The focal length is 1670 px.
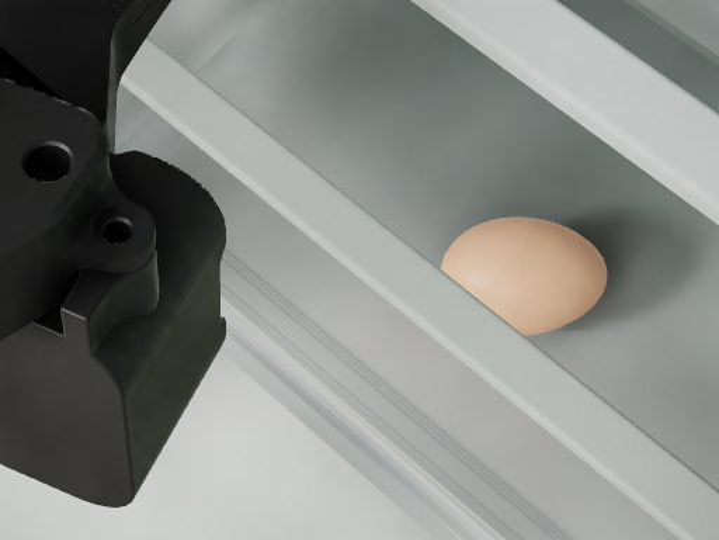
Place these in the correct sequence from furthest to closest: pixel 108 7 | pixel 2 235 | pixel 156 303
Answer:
pixel 108 7, pixel 156 303, pixel 2 235

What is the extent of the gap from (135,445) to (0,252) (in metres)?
0.046

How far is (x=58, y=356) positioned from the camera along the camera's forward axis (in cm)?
21.6

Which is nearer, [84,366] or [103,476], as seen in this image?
[84,366]

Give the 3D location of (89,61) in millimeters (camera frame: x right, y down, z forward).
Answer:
(-47, -36, 288)

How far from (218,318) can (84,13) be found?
0.073 metres

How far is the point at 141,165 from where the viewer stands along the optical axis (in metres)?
0.227

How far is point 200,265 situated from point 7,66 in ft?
0.269

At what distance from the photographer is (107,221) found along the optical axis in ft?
0.690

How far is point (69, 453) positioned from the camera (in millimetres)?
239

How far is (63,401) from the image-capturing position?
226 millimetres

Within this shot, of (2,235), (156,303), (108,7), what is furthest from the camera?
(108,7)

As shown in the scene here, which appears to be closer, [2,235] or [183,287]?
[2,235]

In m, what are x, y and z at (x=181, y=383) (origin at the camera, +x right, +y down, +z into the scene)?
(-0.026, 0.016, 0.243)

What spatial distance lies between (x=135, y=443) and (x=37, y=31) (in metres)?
0.092

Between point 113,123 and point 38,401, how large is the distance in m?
0.080

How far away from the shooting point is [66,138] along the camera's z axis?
0.675 ft

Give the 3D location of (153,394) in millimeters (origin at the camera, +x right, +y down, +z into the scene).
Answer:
(-29, 17, 231)

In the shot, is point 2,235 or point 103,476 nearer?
point 2,235

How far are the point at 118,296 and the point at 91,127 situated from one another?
22mm

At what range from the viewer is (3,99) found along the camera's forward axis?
20.9 cm

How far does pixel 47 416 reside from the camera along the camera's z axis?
0.233 m

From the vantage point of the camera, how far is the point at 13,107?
0.682 ft
